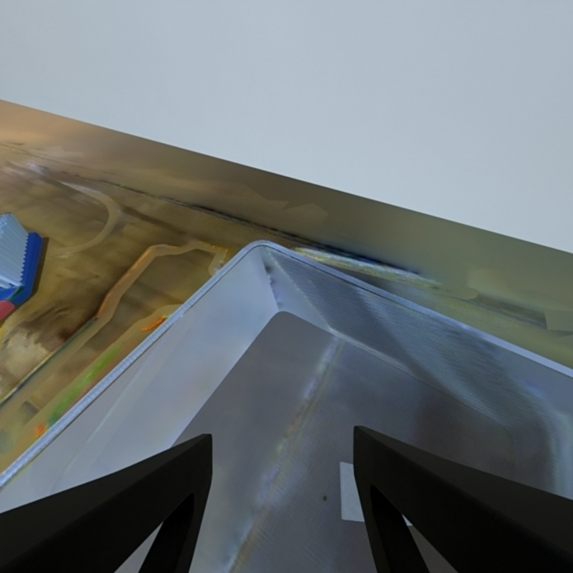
farther-by the surface at <20, 240> vs the surface at <68, 491>: 16.3 cm.
the surface at <404, 550> z distance from camera: 5.0 cm.
the surface at <52, 548> vs the surface at <21, 249> closest: The surface at <52, 548>.
the surface at <566, 571> camera depth: 1.9 cm.
viewer distance to the surface at <445, 493>: 3.3 cm.
